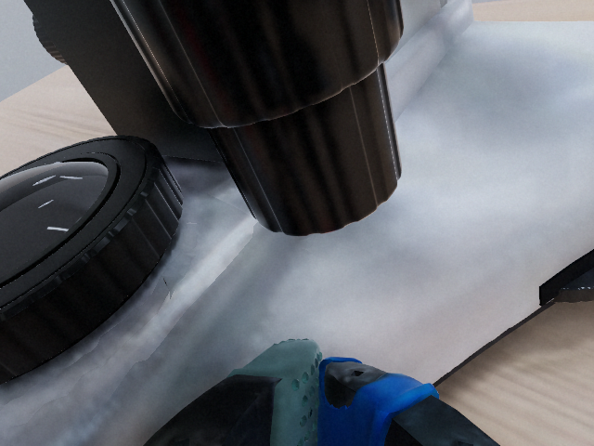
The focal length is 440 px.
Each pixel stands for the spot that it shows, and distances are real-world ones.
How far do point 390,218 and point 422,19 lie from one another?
73 millimetres

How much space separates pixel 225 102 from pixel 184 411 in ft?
0.129

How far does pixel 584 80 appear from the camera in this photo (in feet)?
0.430

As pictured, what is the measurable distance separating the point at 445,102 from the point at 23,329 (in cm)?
11.8

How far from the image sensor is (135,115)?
0.111m

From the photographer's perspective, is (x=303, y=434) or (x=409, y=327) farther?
(x=409, y=327)

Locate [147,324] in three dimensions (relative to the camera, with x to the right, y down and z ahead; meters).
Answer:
(-0.027, 0.018, 0.079)

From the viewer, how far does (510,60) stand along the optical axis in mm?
141

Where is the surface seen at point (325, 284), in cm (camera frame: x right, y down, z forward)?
(0.7, 1.4, 10.2)

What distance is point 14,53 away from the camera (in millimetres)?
1000

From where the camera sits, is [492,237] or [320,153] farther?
[492,237]

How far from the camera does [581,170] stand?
0.378 feet

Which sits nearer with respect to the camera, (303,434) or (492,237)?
(303,434)

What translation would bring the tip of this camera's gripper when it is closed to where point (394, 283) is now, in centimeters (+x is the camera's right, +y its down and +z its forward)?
(2.0, -1.6, 1.2)

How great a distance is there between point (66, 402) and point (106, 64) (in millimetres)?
73

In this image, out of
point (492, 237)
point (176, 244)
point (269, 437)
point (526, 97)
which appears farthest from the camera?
point (526, 97)

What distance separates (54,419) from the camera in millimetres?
71

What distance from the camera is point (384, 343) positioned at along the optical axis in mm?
101

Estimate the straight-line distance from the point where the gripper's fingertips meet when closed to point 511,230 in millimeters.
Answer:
60

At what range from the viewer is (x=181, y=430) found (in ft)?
0.172

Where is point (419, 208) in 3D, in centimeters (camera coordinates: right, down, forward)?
(3.1, -0.4, 11.2)

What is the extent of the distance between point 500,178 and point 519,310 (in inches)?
1.34

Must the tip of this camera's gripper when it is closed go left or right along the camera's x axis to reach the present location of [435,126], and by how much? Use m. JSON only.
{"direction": "right", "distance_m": 0.036}

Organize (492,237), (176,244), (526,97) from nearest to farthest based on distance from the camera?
(176,244) → (492,237) → (526,97)

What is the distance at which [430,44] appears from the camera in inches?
5.40

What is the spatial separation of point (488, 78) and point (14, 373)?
141 mm

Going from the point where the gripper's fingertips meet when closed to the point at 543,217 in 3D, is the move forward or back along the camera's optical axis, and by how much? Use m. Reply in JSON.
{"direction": "forward", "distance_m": 0.018}
